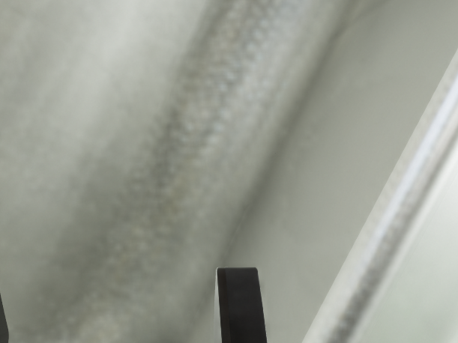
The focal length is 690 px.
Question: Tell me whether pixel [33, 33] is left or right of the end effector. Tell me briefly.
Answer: From what I can see, left.

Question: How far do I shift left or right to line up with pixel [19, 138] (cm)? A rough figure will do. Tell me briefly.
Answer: 5 centimeters to the left, roughly.

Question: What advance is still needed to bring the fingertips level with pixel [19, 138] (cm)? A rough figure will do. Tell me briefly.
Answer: Around 14 centimeters to go.

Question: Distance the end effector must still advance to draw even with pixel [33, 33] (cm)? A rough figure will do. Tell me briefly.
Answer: 16 centimeters forward.

